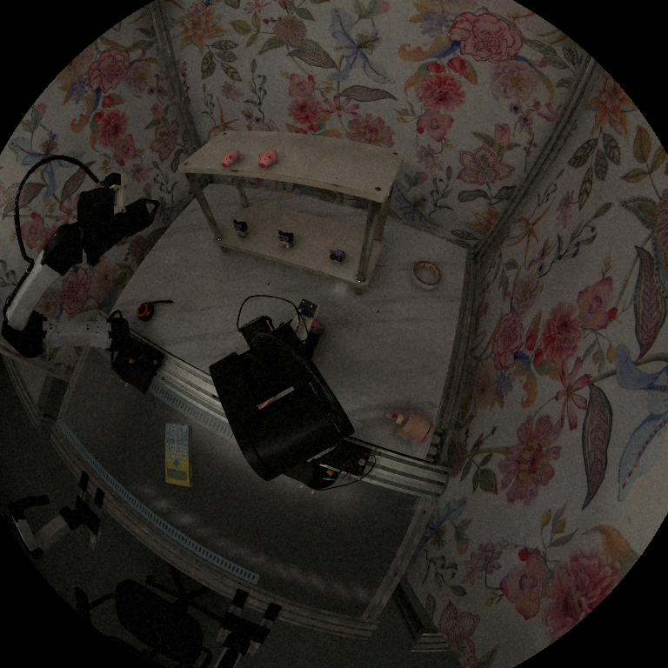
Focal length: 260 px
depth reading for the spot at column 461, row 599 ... 23.3 cm.
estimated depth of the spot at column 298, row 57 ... 42.6 cm.
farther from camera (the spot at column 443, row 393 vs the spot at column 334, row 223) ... The spot at column 334, row 223.
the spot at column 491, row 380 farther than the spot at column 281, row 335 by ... 29.0 cm.
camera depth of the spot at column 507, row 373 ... 47.1 cm.
